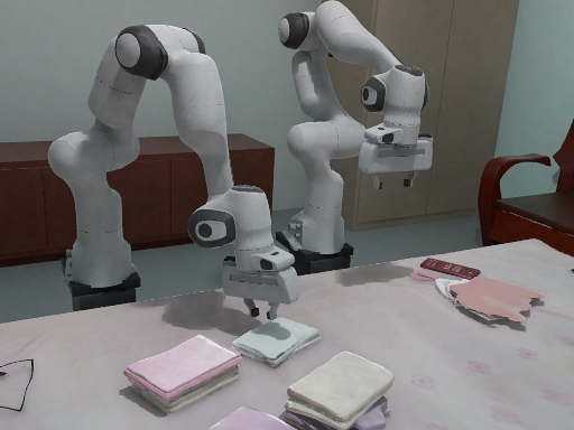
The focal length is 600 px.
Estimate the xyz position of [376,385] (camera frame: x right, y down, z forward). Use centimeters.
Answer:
(15.8, 30.2, 106.9)

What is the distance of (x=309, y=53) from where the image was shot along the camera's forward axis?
5.861 ft

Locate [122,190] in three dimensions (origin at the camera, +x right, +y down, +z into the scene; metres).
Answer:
(-0.803, -0.118, 2.956)

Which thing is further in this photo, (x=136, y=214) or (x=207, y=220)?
(x=136, y=214)

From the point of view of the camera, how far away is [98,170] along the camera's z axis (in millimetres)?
1416

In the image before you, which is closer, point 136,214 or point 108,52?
point 108,52

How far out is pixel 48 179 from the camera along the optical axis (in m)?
2.77

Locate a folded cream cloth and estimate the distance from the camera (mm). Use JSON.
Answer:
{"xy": [341, 407], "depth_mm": 1001}

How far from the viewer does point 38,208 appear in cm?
279.2

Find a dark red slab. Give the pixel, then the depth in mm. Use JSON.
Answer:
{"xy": [464, 271], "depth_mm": 1768}

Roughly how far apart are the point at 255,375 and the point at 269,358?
0.05 metres

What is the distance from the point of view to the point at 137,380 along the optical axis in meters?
1.10

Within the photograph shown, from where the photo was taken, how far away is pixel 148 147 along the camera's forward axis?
3.14 metres

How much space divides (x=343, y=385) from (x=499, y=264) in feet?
3.24

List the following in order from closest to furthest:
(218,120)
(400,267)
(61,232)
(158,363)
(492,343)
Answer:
(158,363), (218,120), (492,343), (400,267), (61,232)

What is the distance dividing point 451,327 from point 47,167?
203.6 cm

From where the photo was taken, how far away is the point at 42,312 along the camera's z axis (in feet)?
8.04

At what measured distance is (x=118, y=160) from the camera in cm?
147.7

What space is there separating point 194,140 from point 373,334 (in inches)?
23.74
